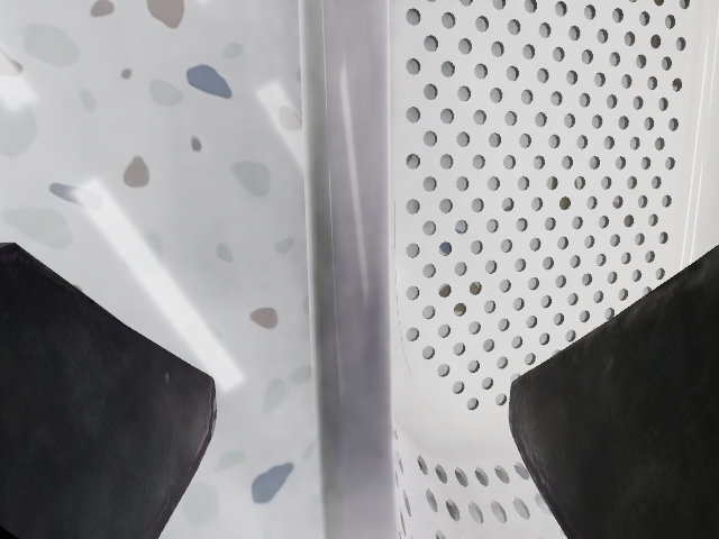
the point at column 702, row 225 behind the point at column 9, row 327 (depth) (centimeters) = 17
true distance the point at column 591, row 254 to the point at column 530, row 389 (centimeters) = 14
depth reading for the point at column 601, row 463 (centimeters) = 6
